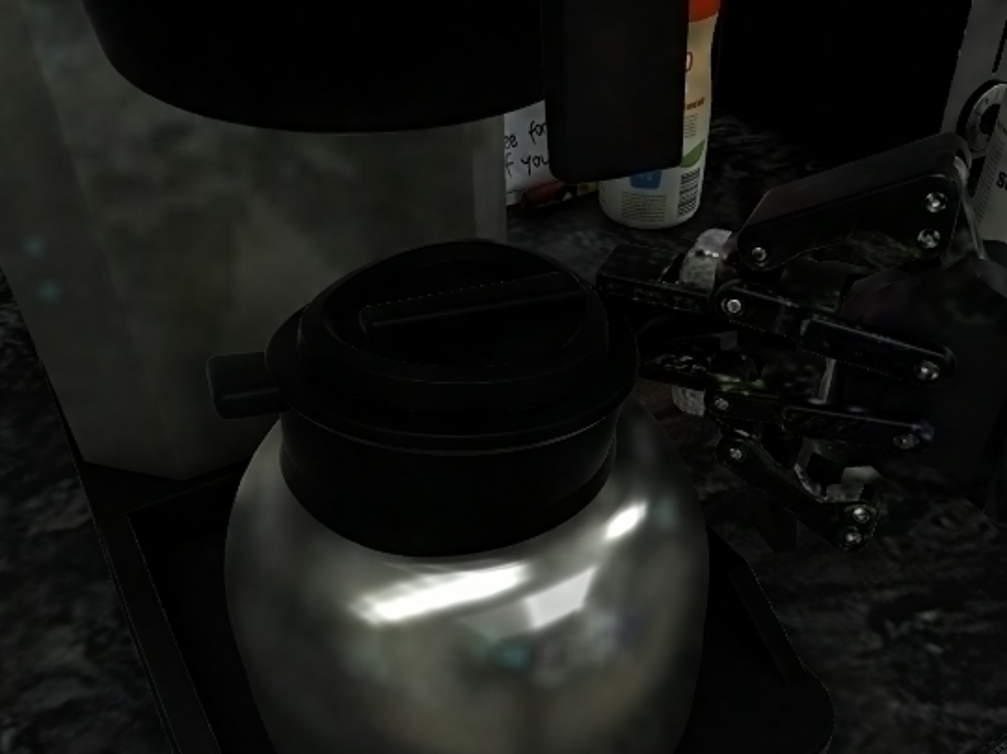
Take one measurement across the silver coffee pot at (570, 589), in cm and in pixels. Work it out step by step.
Physical size ≈ 15.2 cm
Opposite edges: (225, 593), (709, 552)
Size in the image = sqrt((709 - 225)^2 + (593 - 552)^2) = 486 px
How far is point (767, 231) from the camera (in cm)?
27.3
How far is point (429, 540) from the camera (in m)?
0.280
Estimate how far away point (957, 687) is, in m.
0.413
